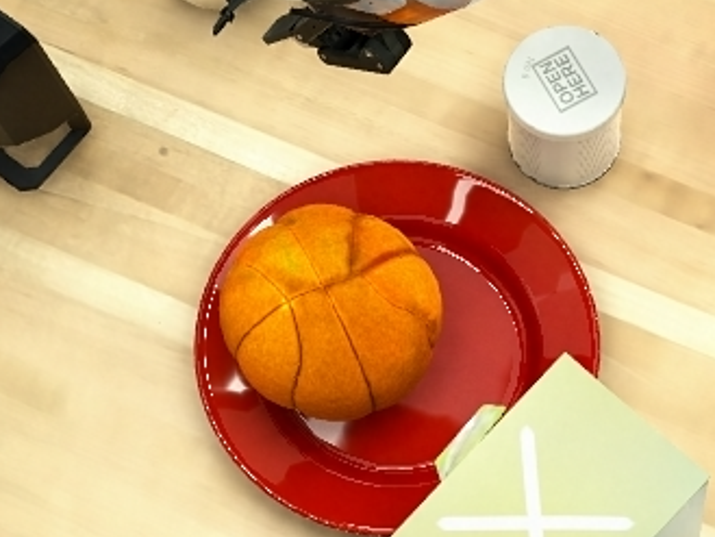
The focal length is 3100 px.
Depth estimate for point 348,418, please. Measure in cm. 196
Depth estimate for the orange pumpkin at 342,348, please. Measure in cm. 191
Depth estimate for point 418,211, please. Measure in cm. 204
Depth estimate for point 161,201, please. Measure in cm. 207
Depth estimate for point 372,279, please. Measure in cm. 192
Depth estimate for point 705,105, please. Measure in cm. 207
